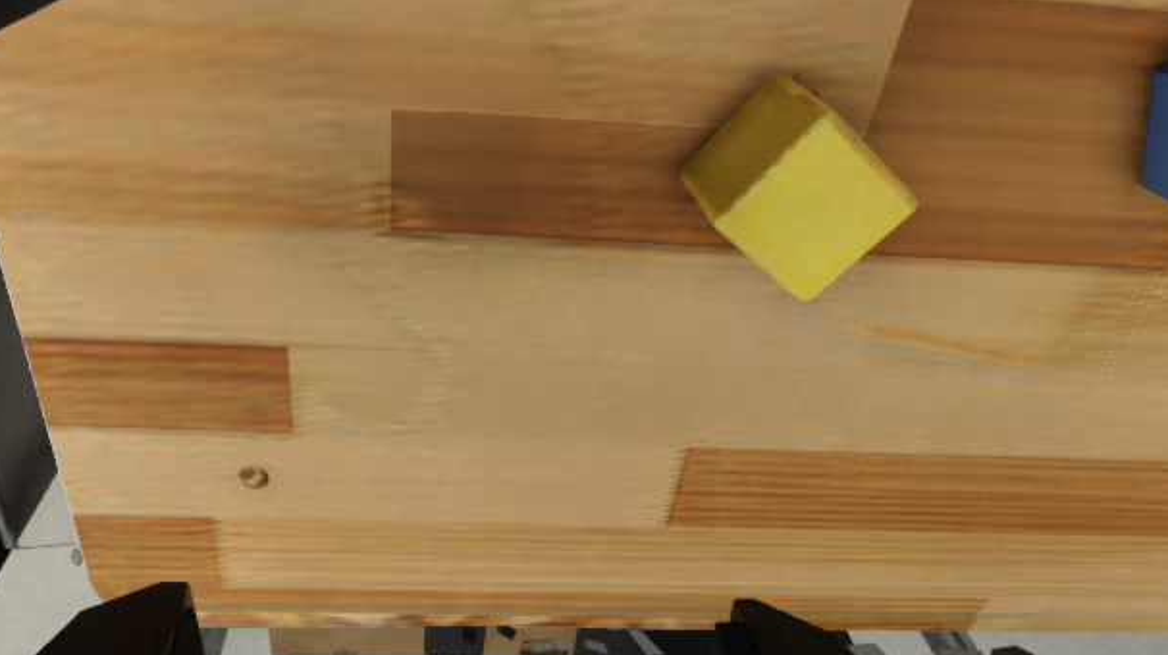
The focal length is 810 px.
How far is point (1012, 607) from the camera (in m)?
0.278
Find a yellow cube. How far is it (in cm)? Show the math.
Position in the image: (833, 205)
Opposite edges: (728, 123), (861, 256)
Span in pixels = √((861 - 728)² + (256 - 123)²) = 188 px
Physical span ≈ 3.9 cm
Depth = focal length × physical span / span in pixels = 810 × 3.9 / 188 = 16.8 cm
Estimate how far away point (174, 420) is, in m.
0.217
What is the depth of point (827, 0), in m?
0.166
